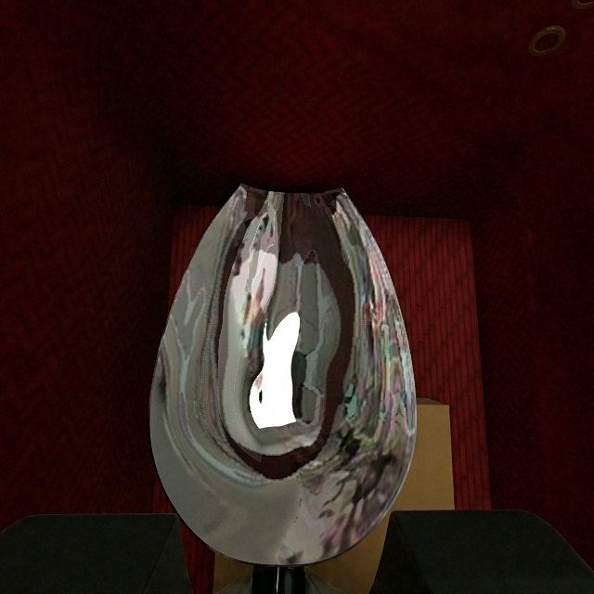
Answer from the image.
### I want to know how far the silver metal scoop at (260, 329) is from the camera. In cm, please. Digits only.
18.8

### How far apart, point to point, are the silver metal scoop at (260, 329) and the point at (174, 55) in cm? Digits only.
12.8

### how far between the point at (42, 137) and the point at (83, 24)
In cm, please. Digits only.
4.2

### Give the depth of the point at (174, 55) relative to the camera. In cm, please. Digits only.
13.6

### How far away does the point at (592, 277) sit from the point where this was shot in cm? Digits only.
16.5

### Estimate the distance between the camera and the point at (338, 400). In cm, please. Digits only.
17.4

### From where this photo was taken, how far away is the point at (83, 24) in cm? Digits only.
11.4

### Need depth of the point at (42, 137) from the camera. In cm, please. Digits only.
10.8

